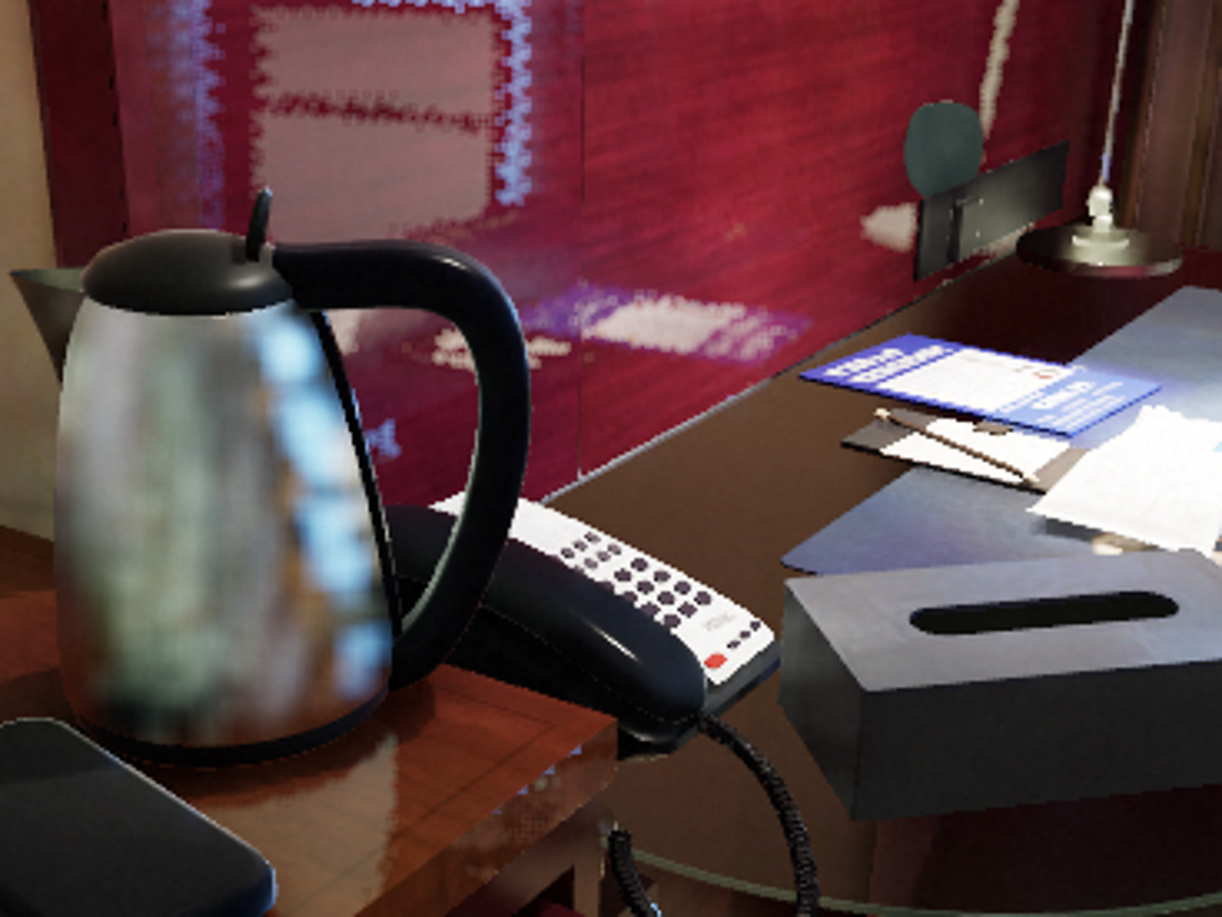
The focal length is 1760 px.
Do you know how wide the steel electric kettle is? The steel electric kettle has a width of 203 mm.
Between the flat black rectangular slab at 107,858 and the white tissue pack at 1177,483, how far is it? From the white tissue pack at 1177,483 to the flat black rectangular slab at 107,858 it is 804 mm.
